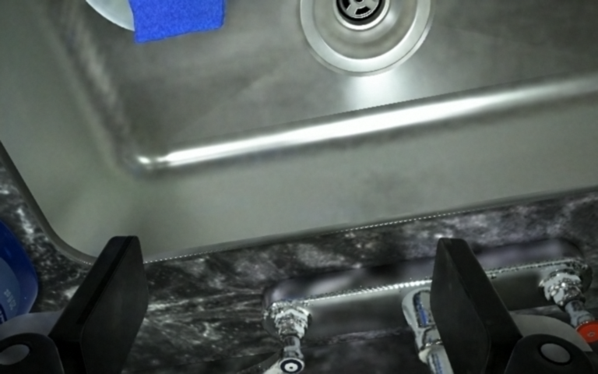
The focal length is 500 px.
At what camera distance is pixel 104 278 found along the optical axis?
0.344 ft

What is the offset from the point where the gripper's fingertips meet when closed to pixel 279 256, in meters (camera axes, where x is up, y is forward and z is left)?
(-0.036, 0.252, 0.013)

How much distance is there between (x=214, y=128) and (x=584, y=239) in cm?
32.9

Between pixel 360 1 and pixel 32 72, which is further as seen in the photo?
pixel 360 1

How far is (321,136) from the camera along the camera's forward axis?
0.484 metres

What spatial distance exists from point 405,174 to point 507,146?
3.63 inches

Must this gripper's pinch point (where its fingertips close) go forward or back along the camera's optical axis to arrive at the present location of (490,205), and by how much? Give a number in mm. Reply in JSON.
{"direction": "forward", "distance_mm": 229}

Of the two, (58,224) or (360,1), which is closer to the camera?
(58,224)

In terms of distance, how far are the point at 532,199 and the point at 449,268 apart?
0.925 ft

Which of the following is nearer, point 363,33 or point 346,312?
point 346,312

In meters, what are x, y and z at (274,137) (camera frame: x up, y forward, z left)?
(0.048, 0.487, 0.024)

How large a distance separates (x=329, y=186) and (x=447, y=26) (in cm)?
17.4

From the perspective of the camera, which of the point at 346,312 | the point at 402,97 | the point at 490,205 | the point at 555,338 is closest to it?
the point at 555,338

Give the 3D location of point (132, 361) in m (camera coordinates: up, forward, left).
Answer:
(-0.156, 0.453, 0.149)

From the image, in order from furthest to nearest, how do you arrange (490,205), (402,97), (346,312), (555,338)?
(402,97), (346,312), (490,205), (555,338)

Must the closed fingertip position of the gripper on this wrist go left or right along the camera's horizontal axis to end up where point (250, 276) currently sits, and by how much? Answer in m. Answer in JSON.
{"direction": "left", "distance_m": 0.036}

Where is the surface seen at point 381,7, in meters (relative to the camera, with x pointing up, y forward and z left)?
(0.168, 0.471, -0.078)

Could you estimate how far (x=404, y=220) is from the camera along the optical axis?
37.0cm

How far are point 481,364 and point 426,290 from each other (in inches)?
11.33

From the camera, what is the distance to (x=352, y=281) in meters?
0.385

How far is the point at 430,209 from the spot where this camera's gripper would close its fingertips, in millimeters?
259

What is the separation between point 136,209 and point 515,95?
0.363 metres

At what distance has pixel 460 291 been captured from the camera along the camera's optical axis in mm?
106

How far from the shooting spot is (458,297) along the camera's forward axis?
0.107 m

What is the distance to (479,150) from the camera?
43.3cm

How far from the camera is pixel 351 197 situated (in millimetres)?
411

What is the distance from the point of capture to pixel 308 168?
1.522 ft
